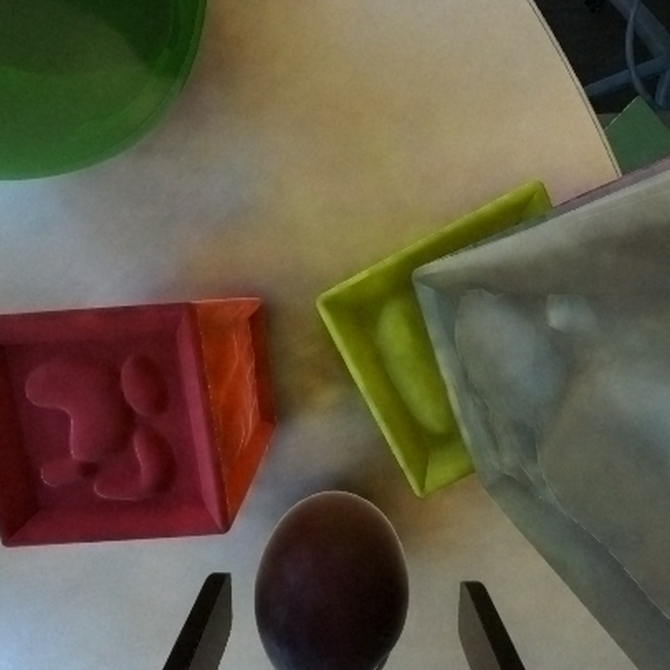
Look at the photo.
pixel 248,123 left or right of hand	Left
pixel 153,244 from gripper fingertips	6 in
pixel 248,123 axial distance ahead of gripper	1 in
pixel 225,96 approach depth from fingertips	1 in
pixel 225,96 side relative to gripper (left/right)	Left
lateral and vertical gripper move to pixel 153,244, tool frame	3 in left; 5 in up
